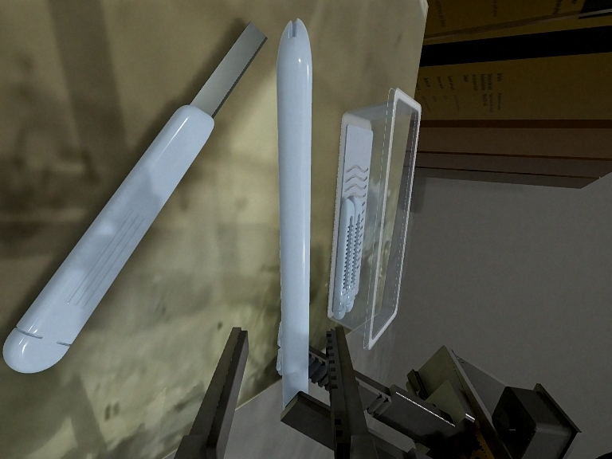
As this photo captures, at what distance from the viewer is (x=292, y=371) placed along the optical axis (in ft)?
0.44

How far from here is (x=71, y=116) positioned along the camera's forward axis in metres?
0.15

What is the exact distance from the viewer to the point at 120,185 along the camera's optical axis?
0.557ft

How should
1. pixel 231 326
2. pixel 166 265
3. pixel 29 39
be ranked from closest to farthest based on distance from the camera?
pixel 29 39 → pixel 166 265 → pixel 231 326

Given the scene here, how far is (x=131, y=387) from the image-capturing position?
19.9 cm

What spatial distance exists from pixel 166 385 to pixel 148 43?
0.20m

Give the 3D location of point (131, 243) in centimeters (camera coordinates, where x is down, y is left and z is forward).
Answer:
(0.7, 8.8, 17.2)

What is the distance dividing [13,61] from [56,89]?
0.052 feet

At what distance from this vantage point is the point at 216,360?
0.26 metres

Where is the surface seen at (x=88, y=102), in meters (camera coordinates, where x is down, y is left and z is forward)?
(-0.059, 0.100, 0.157)

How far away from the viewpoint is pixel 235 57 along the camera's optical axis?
0.712 ft

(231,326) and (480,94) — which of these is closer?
(231,326)

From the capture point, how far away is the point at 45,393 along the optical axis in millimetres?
159

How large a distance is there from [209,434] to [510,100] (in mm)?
1462

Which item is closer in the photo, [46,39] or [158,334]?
[46,39]

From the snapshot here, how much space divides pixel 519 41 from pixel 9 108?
1172 millimetres

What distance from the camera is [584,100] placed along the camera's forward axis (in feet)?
3.74
